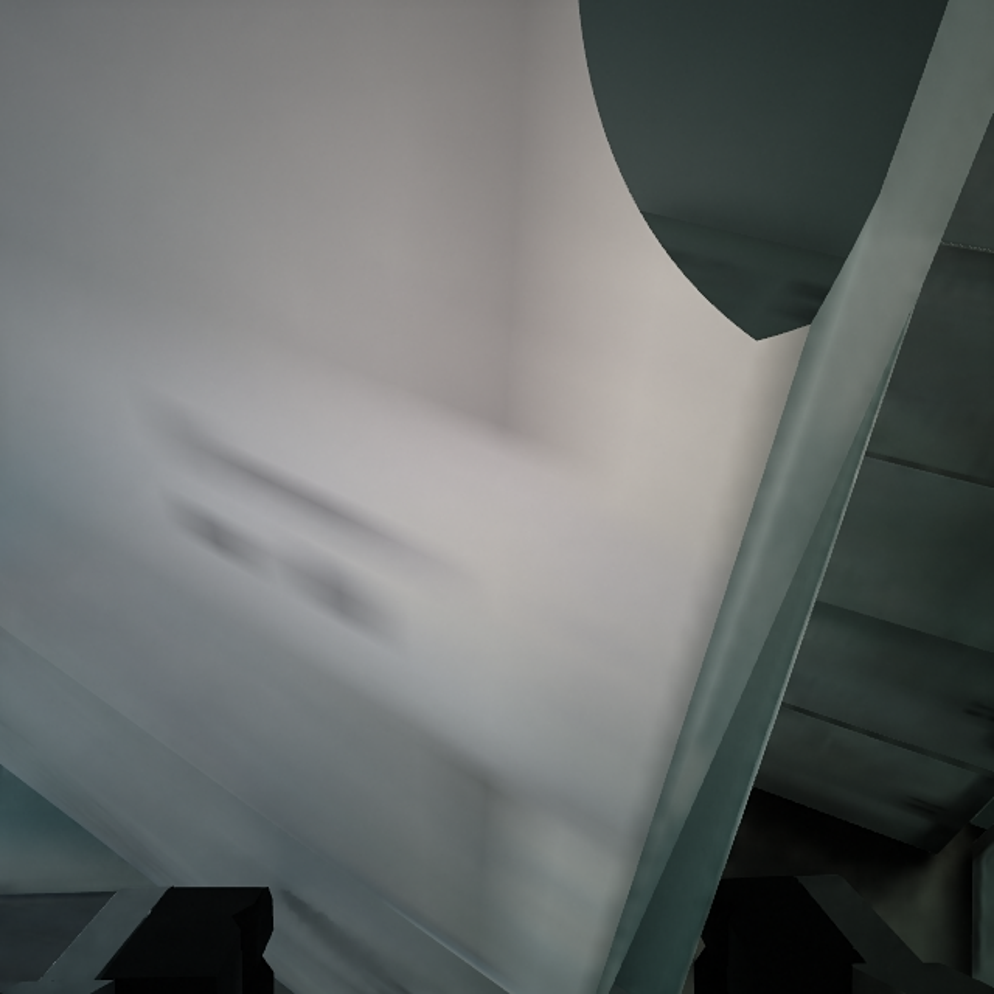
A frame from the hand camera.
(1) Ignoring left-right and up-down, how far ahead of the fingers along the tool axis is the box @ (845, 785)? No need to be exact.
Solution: 0.25 metres
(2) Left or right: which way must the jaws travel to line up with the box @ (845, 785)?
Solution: right
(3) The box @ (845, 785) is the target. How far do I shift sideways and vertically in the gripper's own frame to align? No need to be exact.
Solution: right 0.16 metres / down 0.08 metres
